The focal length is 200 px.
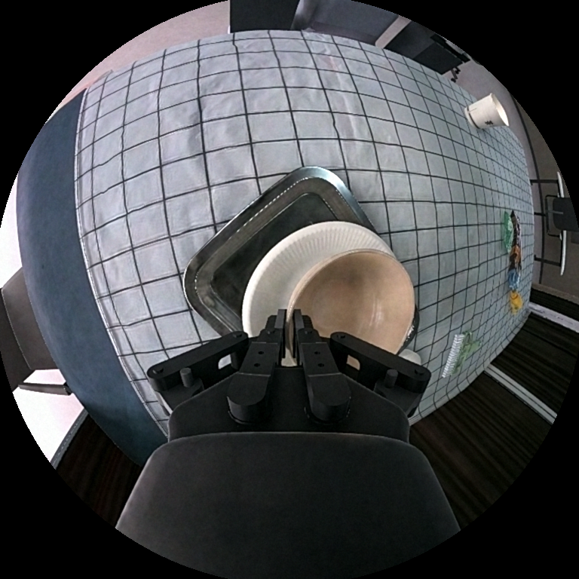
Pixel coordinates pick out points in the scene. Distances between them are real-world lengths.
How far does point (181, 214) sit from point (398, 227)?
0.240m

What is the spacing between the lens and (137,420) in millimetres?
211

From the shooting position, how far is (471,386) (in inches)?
14.11

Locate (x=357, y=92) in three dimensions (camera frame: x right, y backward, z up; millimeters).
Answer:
(86, -160, 248)

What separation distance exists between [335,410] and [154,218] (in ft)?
0.687

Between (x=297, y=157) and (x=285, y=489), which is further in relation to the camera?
(x=297, y=157)

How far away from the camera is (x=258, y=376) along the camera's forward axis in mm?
64

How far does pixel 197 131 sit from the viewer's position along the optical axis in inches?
5.75

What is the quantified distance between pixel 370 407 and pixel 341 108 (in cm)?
27.3

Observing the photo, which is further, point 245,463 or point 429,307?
point 429,307

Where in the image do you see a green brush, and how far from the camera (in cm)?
[459, 346], 29.3 cm

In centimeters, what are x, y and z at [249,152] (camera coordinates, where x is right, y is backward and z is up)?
(-3.8, -16.4, 13.2)

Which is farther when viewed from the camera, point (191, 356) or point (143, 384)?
point (143, 384)

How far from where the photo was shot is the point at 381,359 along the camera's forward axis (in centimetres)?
8.4

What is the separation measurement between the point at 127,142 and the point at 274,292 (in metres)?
0.236

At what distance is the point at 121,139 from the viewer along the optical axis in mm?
125

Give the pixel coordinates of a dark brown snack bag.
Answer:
[516, 275]

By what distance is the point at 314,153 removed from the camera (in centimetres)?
17.6

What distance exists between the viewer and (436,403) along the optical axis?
1.054ft
